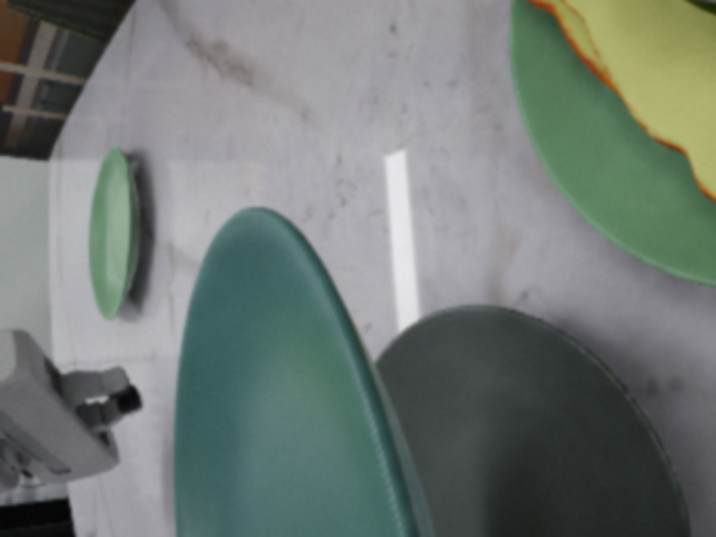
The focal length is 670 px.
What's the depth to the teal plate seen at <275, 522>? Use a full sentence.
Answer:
The camera is separated from the teal plate seen at <275, 522> by 0.167 m.
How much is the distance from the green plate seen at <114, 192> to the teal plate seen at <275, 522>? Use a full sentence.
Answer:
The teal plate seen at <275, 522> lies at a distance from the green plate seen at <114, 192> of about 0.611 m.
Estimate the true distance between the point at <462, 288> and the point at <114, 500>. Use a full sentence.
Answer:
Measured in 3D, the distance from the point at <462, 288> to the point at <114, 500> is 0.668 m.
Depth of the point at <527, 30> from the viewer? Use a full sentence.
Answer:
Measured from the camera, the point at <527, 30> is 0.224 m away.
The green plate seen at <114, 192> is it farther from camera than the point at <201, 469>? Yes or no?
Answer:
Yes.
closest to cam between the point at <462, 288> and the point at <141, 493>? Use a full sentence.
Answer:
Between the point at <462, 288> and the point at <141, 493>, the one more in the foreground is the point at <462, 288>.
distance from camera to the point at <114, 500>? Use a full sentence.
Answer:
The depth of the point at <114, 500> is 0.770 m.
